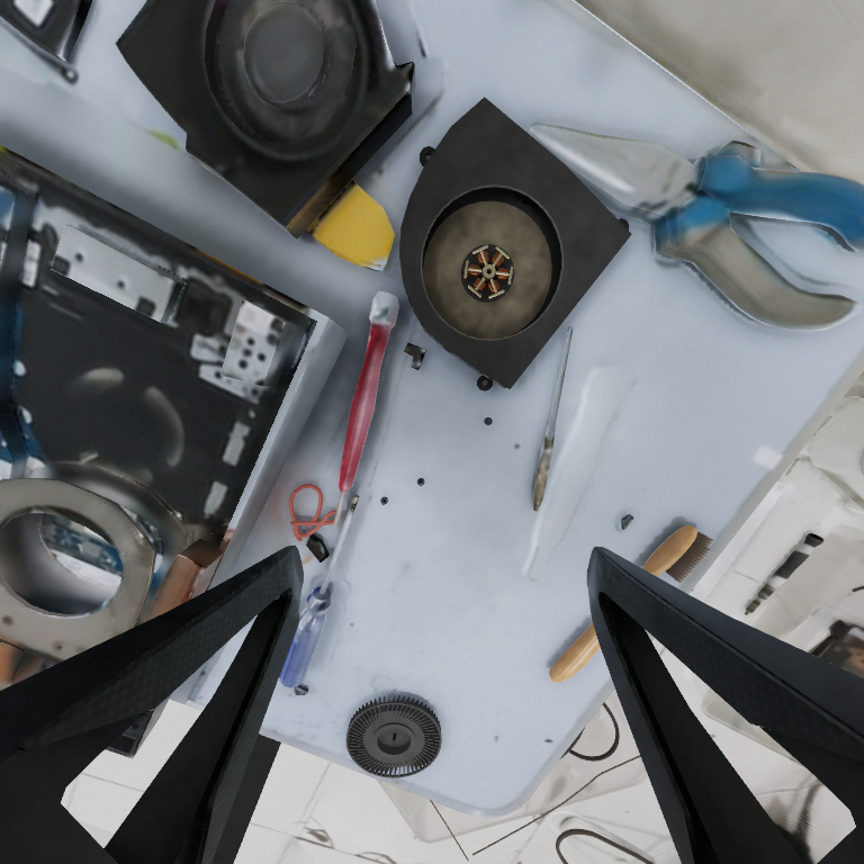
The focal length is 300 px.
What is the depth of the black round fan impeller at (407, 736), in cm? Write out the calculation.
Actual span ≈ 5.9 cm
Endpoints: (346, 736), (442, 736)
Apparent span = 442 − 346 = 96 px
Distance = focal length × actual span ÷ apparent span = 300 × 5.9 ÷ 96 = 18.4 cm
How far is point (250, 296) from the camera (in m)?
0.110
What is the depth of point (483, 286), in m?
0.138
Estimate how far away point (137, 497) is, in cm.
13.3
